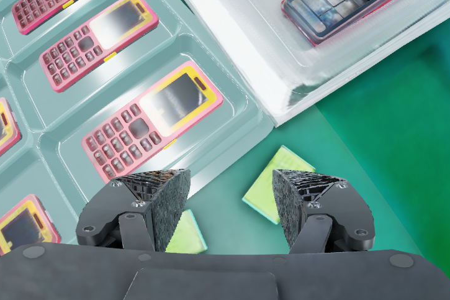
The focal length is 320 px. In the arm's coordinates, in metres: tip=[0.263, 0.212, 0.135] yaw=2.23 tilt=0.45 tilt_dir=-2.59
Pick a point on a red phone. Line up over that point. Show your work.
Red phone: at (118, 141)
Where the gripper would land: (228, 188)
Gap right in the image ≈ -0.089 m
Gap up in the image ≈ 0.034 m
Image right, in the arm's axes = (cos(yaw), sin(yaw)) = (cos(2.23), sin(2.23)) = (-0.612, 0.790)
Image up, in the arm's axes = (-sin(yaw), cos(yaw)) = (-0.790, -0.612)
Move = gap right · image right + gap up · image up = -0.089 · (-0.612, 0.790) + 0.034 · (-0.790, -0.612) = (0.028, -0.091) m
Target = tip + move = (0.263, 0.212) + (0.028, -0.091) = (0.291, 0.121) m
Length of the move = √(0.028² + (-0.091)²) = 0.095 m
Already lined up (within 0.02 m)? 0.095 ≥ 0.02, so no
